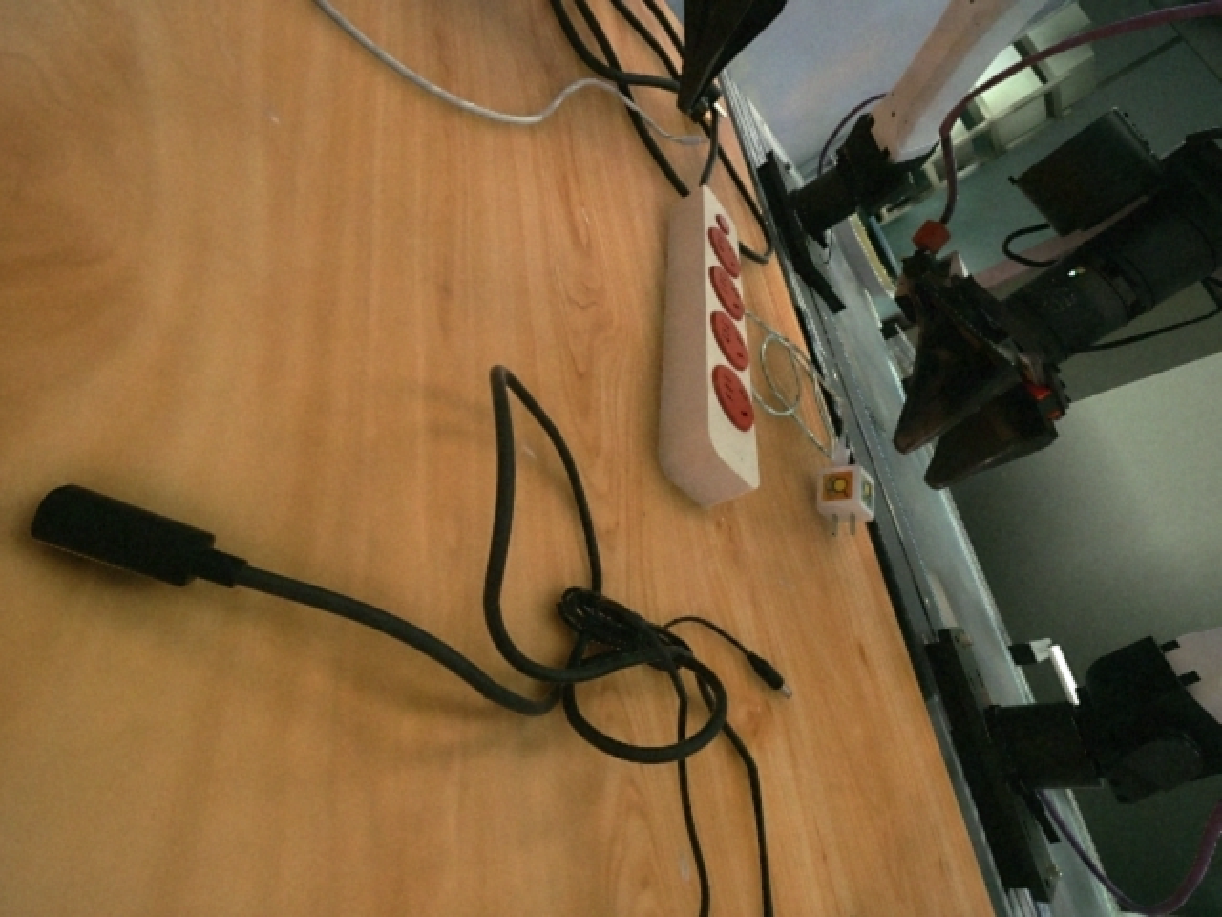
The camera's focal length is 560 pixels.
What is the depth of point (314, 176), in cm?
17.1
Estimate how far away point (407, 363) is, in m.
0.172
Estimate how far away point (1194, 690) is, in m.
0.378
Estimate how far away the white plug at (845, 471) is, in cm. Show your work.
Actual span ≈ 6.3 cm
Edges: (845, 439), (845, 521)
Apparent span = 521 - 439 = 82 px
Depth = focal length · actual span / apparent span = 560 · 6.3 / 82 = 43.0 cm
